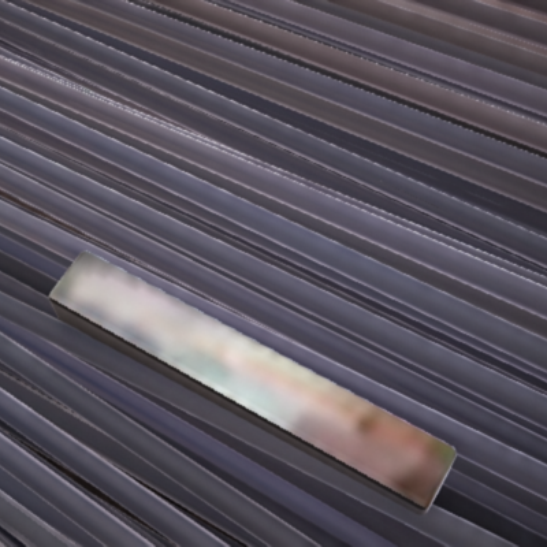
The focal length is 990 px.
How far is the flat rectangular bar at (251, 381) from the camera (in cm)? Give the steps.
Actual size ≈ 16.9 cm
Edge pixels: (60, 279), (441, 484)
Apparent size = √((441 - 60)² + (484 - 279)²) = 433 px
Depth = focal length × actual size / apparent size = 990 × 16.9 / 433 = 38.6 cm
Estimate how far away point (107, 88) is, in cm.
49.2
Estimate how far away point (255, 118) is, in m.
0.463
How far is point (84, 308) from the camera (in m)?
0.399
